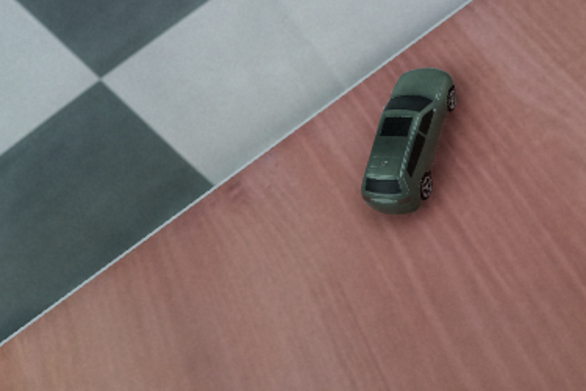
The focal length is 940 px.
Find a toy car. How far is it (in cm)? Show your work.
Position in the image: (432, 96)
Edges: (388, 214), (430, 67)
Size in the image = sqrt((430 - 388)**2 + (214 - 67)**2) = 153 px
Physical size ~ 6.8 cm
Distance from the camera = focal length * physical size / size in the image = 940 * 6.8 / 153 = 41.8 cm
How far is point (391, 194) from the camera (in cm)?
37.7
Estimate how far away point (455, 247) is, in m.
0.370
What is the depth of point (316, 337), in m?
0.377
